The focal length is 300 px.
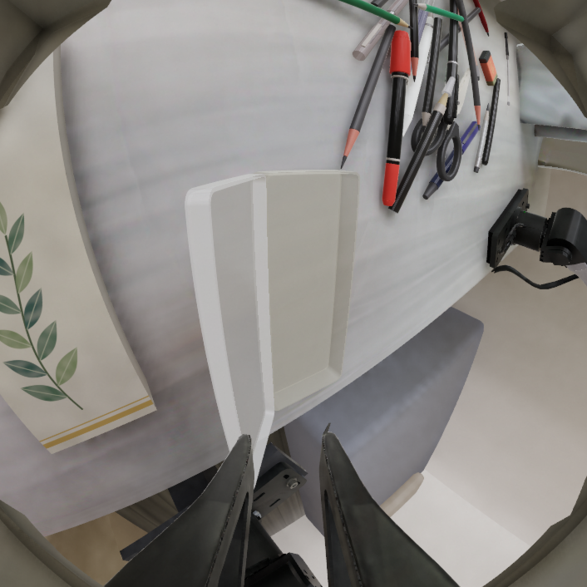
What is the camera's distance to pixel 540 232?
35.9 centimetres

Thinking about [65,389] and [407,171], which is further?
[407,171]

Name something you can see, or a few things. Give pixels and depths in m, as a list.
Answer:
- black-handled scissors (442, 135): 0.214 m
- pale grey pencil case (282, 305): 0.198 m
- orange-red eraser (488, 66): 0.231 m
- clear pen (364, 51): 0.145 m

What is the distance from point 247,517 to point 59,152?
137mm

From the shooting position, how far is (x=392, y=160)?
19.6 cm

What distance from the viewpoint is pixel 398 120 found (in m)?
0.18

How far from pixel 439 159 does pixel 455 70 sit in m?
0.09

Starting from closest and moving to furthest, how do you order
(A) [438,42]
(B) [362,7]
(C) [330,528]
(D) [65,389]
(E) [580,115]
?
(C) [330,528], (D) [65,389], (B) [362,7], (A) [438,42], (E) [580,115]

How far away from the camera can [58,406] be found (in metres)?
0.10

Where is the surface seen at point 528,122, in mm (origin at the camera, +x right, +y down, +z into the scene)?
(404, -298, 340)

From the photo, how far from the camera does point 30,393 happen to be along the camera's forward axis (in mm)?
92

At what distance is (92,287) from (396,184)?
205 mm

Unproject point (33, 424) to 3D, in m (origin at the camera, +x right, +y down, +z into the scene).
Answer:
(-0.126, 0.063, 0.095)

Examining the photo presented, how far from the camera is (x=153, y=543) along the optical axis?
0.131 ft

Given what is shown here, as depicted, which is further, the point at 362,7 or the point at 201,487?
the point at 201,487

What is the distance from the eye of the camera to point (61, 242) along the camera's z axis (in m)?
0.09

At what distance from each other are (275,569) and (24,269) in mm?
294

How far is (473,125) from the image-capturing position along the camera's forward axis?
0.813 ft
